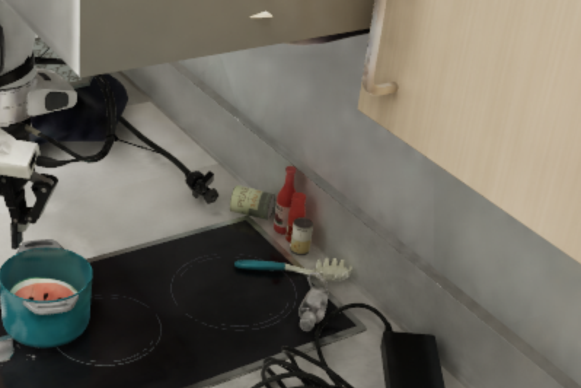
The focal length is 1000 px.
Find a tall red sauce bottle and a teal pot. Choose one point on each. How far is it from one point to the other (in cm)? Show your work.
Tall red sauce bottle: pixel (283, 218), depth: about 150.7 cm
Teal pot: pixel (47, 318), depth: about 120.9 cm
Difference across the image: about 31.0 cm
Depth difference = 150.7 - 120.9 = 29.8 cm
Total distance = sqrt(difference across the image^2 + depth difference^2) = sqrt(31.0^2 + 29.8^2) = 43.0 cm
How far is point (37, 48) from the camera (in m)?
1.860
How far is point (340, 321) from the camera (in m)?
1.344
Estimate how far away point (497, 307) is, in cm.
122.0
